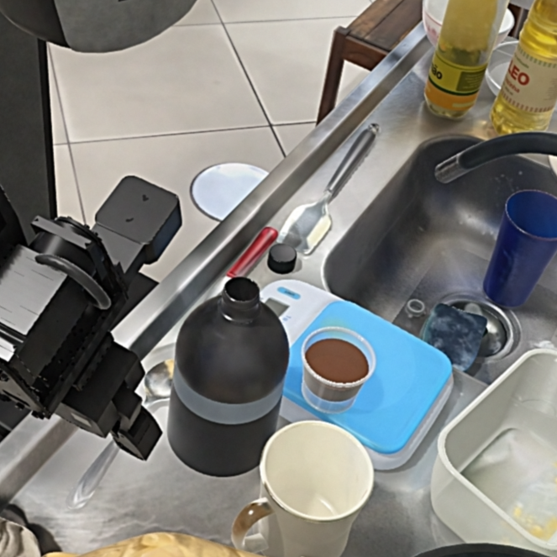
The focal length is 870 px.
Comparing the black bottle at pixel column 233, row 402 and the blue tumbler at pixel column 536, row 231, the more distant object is the blue tumbler.
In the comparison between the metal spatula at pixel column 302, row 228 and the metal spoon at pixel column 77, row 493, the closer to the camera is the metal spoon.
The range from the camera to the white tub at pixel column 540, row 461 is 80 centimetres.
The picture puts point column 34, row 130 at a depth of 111 centimetres.
